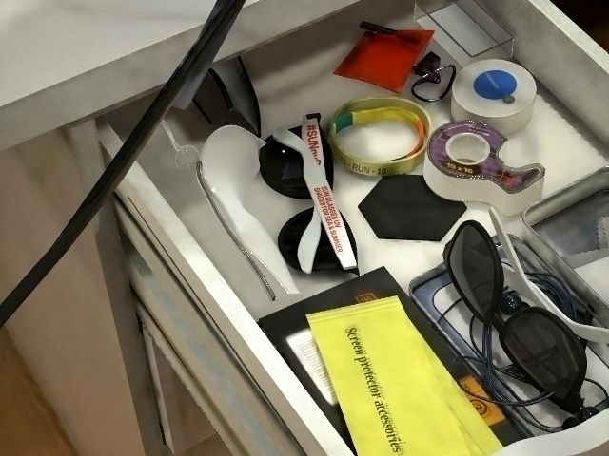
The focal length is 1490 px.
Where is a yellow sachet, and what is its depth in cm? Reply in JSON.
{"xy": [377, 354], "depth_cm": 87.6}
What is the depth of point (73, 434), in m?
1.546
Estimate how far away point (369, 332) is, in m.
0.889
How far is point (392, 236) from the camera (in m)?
0.957
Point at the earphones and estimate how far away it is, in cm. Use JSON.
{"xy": [485, 360], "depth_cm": 87.5}
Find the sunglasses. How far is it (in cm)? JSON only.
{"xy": [564, 365], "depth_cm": 84.4}
